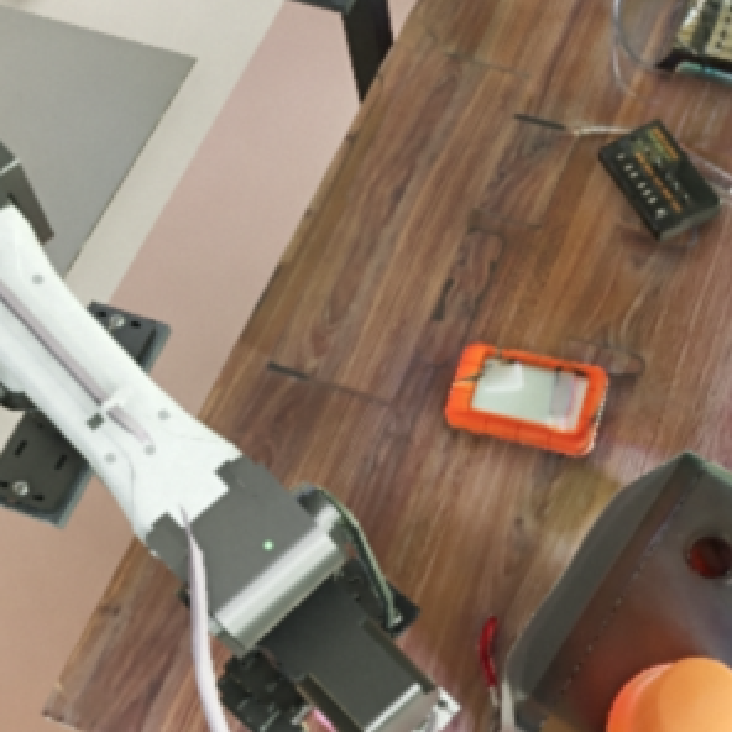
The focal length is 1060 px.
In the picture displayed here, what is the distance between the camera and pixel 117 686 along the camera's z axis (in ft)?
2.803

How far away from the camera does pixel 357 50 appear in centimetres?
136.5

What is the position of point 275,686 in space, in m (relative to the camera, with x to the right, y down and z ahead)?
(-0.058, 0.204, 0.660)

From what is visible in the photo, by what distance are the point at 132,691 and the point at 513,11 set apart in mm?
785

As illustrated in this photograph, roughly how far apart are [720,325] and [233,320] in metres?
1.163

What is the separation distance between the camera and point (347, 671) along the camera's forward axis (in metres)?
0.532

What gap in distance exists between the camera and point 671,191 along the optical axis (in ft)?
3.281

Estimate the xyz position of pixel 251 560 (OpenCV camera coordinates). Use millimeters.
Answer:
(-55, 94, 508)

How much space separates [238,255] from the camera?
6.678 feet

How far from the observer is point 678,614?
0.540 meters

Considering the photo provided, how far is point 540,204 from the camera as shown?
1038 millimetres

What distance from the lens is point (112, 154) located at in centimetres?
218.7
